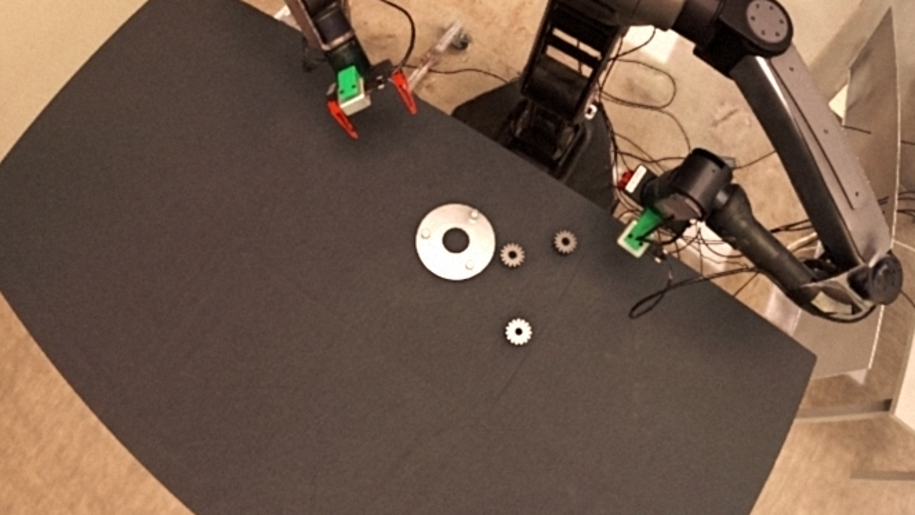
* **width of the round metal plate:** 14 centimetres
